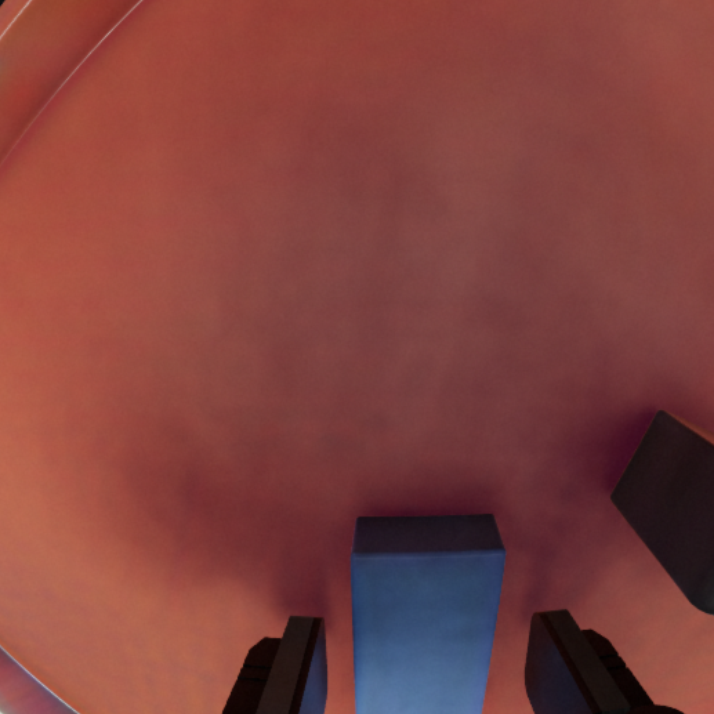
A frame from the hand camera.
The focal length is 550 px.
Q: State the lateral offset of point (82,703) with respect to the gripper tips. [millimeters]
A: 105 millimeters to the left
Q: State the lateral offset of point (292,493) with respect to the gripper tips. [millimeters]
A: 29 millimeters to the left
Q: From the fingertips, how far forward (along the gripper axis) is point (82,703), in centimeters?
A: 2.6 centimeters
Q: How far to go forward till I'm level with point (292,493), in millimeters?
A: 12 millimeters
